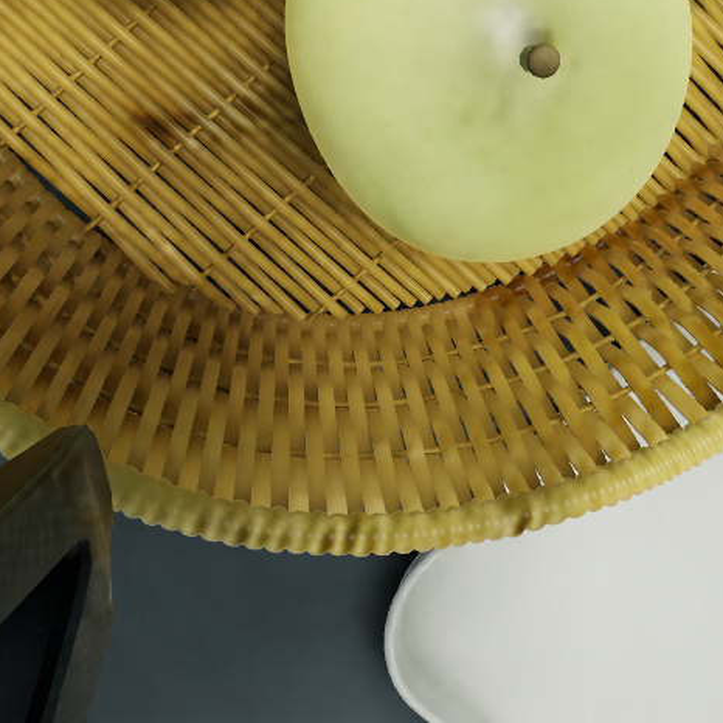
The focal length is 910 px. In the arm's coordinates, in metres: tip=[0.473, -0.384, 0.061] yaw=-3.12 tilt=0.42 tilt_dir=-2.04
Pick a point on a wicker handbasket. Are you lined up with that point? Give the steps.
Wicker handbasket: pixel (196, 439)
Going straight down, the gripper lands at: (325, 260)
Offset right in the picture: about -0.027 m
Offset up in the picture: about -0.021 m
Picture right, in the arm's axes = (cos(yaw), sin(yaw)) = (cos(-3.12), sin(-3.12)) = (-1.000, -0.022)
Picture up, in the arm's axes = (-sin(yaw), cos(yaw)) = (0.022, -1.000)
Move = offset right * picture right + offset up * picture up = -0.027 * (-1.000, -0.022) + (-0.021) * (0.022, -1.000) = (0.027, 0.022) m
Target = tip + move = (0.473, -0.384) + (0.027, 0.022) = (0.500, -0.362) m
Length of the move = sqrt(0.027^2 + 0.022^2) = 0.035 m
Lined up (within 0.02 m)? 0.035 >= 0.02, so no
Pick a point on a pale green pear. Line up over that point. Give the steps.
Pale green pear: pixel (525, 25)
Going straight down, the gripper lands at: (325, 260)
Offset right in the picture: about 0.023 m
Offset up in the picture: about 0.051 m
Picture right, in the arm's axes = (cos(yaw), sin(yaw)) = (cos(-3.12), sin(-3.12)) = (-1.000, -0.022)
Picture up, in the arm's axes = (-sin(yaw), cos(yaw)) = (0.022, -1.000)
Move = offset right * picture right + offset up * picture up = 0.023 * (-1.000, -0.022) + 0.051 * (0.022, -1.000) = (-0.022, -0.052) m
Target = tip + move = (0.473, -0.384) + (-0.022, -0.052) = (0.451, -0.436) m
Length of the move = sqrt((-0.022)^2 + (-0.052)^2) = 0.056 m
Lined up already (within 0.02 m)? 0.056 >= 0.02, so no
